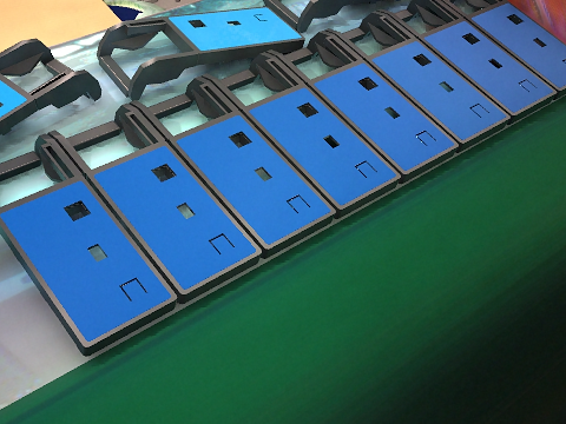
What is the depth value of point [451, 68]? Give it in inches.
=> 30.0 in
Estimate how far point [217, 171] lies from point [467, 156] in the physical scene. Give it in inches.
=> 9.6 in
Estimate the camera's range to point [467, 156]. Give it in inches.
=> 27.9 in
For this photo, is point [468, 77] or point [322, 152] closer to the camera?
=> Point [322, 152]
